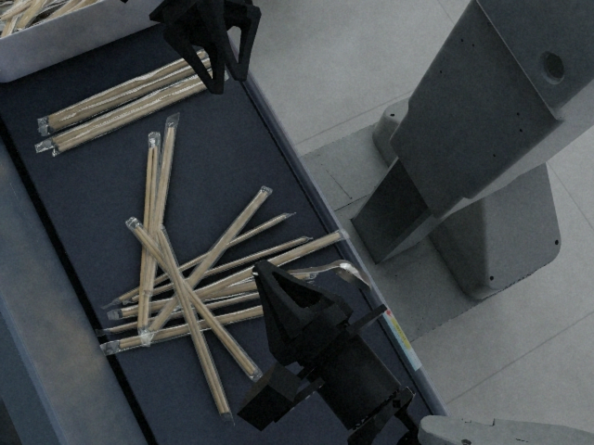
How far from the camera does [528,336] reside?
1.74m

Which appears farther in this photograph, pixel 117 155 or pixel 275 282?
pixel 117 155

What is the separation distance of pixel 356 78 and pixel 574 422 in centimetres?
111.3

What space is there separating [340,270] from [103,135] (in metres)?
0.38

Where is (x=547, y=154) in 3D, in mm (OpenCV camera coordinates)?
(353, -96, 918)

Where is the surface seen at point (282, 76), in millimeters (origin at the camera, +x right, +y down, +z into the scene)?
(-42, -423, 1881)

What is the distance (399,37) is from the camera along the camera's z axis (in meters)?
1.98

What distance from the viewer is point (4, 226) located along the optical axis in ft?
1.46

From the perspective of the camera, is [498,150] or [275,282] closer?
[275,282]

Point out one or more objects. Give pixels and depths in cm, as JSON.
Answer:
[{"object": "silver spoon", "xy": [360, 275], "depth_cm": 63.3}]

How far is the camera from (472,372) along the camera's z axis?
1.69 metres

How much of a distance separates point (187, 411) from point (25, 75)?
473 millimetres

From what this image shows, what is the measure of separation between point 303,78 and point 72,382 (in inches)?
62.16

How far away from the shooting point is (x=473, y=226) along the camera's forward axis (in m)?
1.37

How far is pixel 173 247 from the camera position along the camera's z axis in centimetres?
80.6

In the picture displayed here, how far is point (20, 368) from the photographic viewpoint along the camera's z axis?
0.31 m

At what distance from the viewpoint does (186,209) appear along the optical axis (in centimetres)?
82.3

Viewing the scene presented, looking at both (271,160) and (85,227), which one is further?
(271,160)
